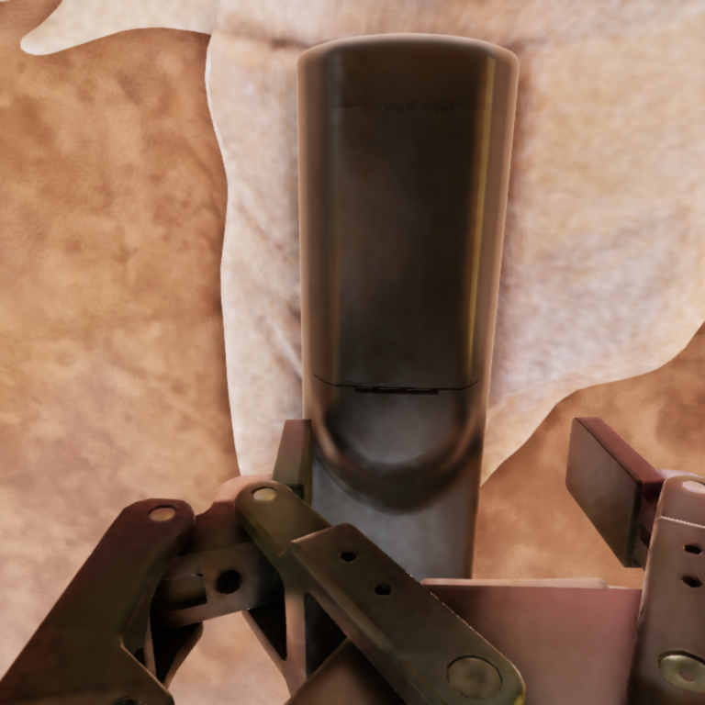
[request] Please tell me whether the surface at (102, 655) or the black remote control at (407, 491) is farther from the camera.
[reply] the black remote control at (407, 491)
[request] What's the distance to the surface at (83, 386) from the camera position, in meters?
[reply] 0.180 m
[request] Depth estimate for the surface at (184, 417), please. (in meters)
[reply] 0.187 m
